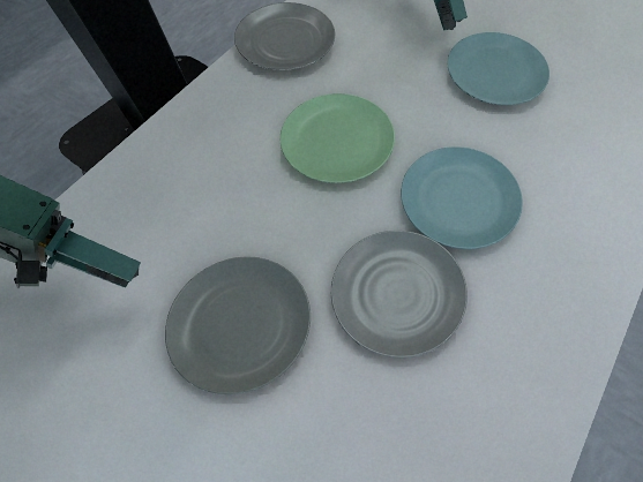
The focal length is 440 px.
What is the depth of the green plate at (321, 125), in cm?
70.2
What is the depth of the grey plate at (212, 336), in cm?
55.5
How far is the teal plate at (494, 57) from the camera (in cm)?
79.7
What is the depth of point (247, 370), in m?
0.545
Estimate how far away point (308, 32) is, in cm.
82.3
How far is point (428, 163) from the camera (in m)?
0.689
